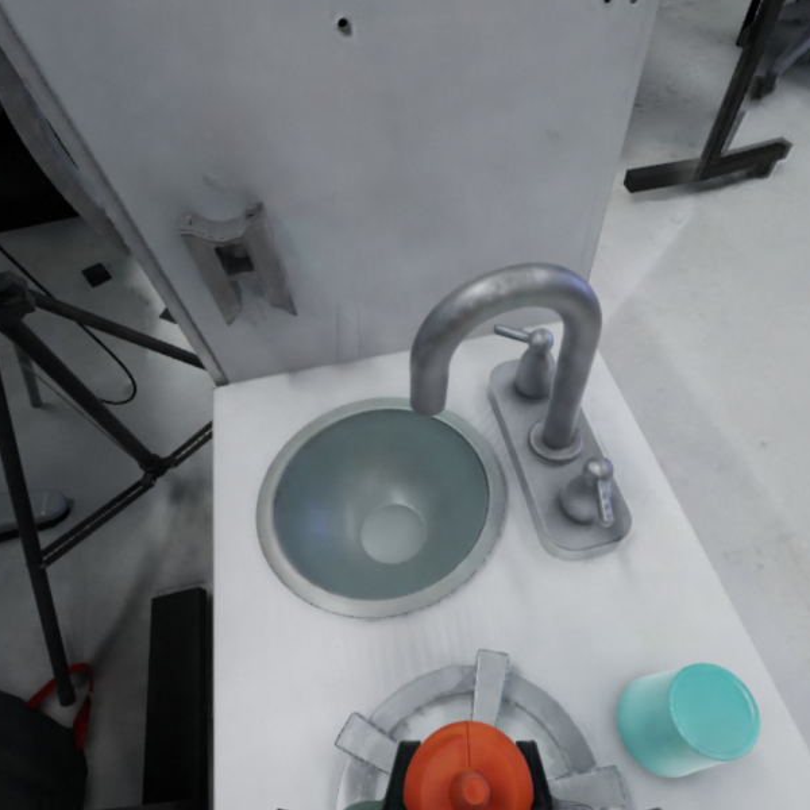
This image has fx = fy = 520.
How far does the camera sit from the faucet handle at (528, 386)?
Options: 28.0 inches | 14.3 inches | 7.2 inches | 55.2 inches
14.3 inches
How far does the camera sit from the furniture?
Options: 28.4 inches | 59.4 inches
59.4 inches
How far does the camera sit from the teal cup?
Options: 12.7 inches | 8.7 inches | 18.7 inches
8.7 inches
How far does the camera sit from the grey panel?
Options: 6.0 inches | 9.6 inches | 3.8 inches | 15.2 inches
9.6 inches
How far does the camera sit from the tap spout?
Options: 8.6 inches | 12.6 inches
8.6 inches
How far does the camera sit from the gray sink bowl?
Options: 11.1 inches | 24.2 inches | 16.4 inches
16.4 inches
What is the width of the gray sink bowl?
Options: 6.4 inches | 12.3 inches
6.4 inches
